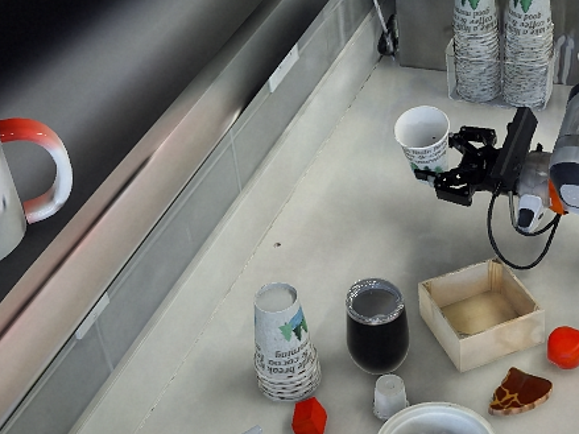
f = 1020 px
[request] I want the one farther from the camera, pixel <329, 139> or the wooden box seen at <503, 311>. Tell me briefly.
[reply] Farther: pixel <329, 139>
[request] How far is pixel <578, 201> from me, looking through this camera? In m, please. Tell me briefly.
[reply] It's 1.46 metres away.
[request] What is the distance between the camera and pixel <234, 428>? In m, please. Tell me briefly.
[reply] Approximately 1.39 metres.
